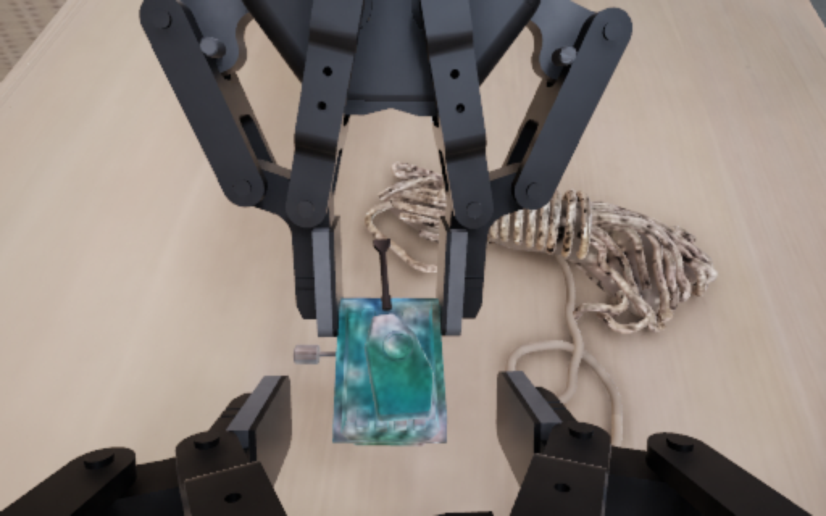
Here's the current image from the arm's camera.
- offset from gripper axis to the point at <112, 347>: left by 0.153 meters, down by 0.021 meters
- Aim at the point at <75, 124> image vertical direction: up
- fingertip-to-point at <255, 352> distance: 0.151 meters
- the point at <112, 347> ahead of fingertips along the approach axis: 0.131 meters
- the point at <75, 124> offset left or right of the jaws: left by 0.227 meters
